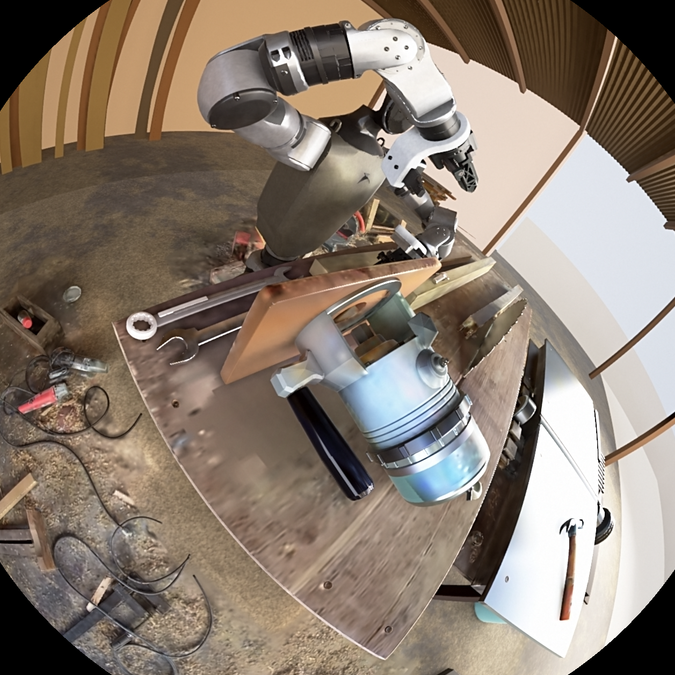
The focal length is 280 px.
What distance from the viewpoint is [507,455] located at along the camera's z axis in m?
0.498

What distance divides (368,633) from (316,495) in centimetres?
17.6

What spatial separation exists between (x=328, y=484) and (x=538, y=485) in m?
0.488

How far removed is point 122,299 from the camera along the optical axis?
116.0 centimetres

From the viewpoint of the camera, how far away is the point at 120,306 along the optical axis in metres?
1.133

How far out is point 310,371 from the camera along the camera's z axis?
0.255 meters

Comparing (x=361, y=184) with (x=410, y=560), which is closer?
(x=410, y=560)

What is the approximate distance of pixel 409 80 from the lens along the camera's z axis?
0.163 meters

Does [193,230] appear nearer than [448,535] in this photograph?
No

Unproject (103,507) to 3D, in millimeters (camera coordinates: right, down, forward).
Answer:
(-821, 594, 611)

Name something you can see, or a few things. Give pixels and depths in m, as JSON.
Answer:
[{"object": "open end wrench", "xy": [220, 329], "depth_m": 0.330}, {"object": "combination wrench", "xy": [259, 285], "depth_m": 0.406}, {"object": "red angle grinder", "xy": [62, 392], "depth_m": 0.717}]

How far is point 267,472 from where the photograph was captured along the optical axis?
0.259 metres

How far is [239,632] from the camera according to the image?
0.545 m

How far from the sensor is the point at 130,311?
115.0 cm

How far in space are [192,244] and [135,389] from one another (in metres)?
1.081

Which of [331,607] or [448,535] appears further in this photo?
[448,535]

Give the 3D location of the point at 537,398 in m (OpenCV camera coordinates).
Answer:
(0.616, 0.188, 0.702)

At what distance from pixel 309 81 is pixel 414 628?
5.381 ft
